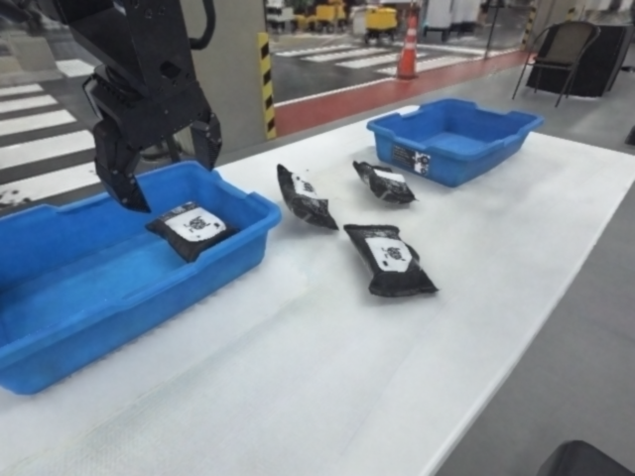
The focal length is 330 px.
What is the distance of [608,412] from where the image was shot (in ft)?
3.35

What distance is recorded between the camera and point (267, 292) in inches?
15.77

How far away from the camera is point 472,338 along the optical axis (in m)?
0.34

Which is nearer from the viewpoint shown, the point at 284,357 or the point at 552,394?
the point at 284,357

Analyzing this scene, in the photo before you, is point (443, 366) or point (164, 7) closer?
point (164, 7)

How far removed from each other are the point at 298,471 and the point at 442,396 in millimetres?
139

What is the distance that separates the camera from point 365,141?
0.80 m

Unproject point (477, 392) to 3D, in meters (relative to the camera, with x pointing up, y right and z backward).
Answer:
(-0.139, 0.145, -0.298)

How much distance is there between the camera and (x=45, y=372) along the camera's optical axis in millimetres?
287

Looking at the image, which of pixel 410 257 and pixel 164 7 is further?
pixel 410 257

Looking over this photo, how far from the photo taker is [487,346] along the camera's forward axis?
336mm

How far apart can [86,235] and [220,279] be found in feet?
0.71

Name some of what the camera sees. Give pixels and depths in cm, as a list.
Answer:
- black packet (294,184): 51.7 cm
- empty blue bin (453,147): 76.2 cm

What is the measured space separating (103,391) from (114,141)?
22.7cm

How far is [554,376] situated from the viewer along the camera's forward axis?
1118mm

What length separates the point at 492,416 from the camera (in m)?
1.01

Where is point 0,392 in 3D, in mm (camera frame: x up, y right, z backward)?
(-141, -290, -302)

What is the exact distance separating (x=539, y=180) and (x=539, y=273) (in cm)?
29.1
